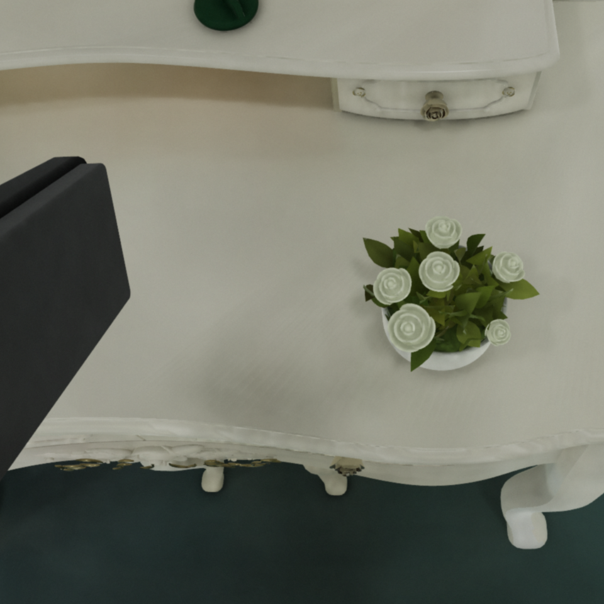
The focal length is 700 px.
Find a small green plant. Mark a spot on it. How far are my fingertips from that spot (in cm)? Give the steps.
Where the fingertips would meet: at (375, 196), depth ≈ 11.1 cm
Small green plant: at (440, 302), depth ≈ 47.9 cm
Ahead = object depth - fingertip depth = 47.9 - 11.1 = 36.8 cm
Right of the fingertips ≈ 4.8 cm
Down from the fingertips ≈ 1.7 cm
Straight-line distance = √(ahead² + right² + down²) = √(36.8² + 4.8² + 1.7²) = 37.2 cm
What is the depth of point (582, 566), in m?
1.214
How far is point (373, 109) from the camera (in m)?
0.649
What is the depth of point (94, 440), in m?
0.685
